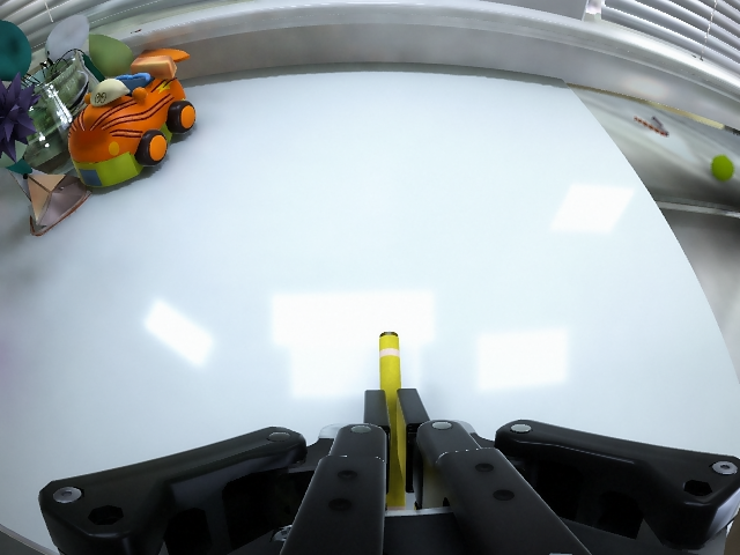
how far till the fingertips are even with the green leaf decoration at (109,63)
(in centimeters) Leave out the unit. 12.3
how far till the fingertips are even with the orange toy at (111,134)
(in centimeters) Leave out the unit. 8.6
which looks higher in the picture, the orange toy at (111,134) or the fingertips the orange toy at (111,134)
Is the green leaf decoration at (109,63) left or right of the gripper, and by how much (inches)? left: 9.9
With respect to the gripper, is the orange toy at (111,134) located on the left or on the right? left
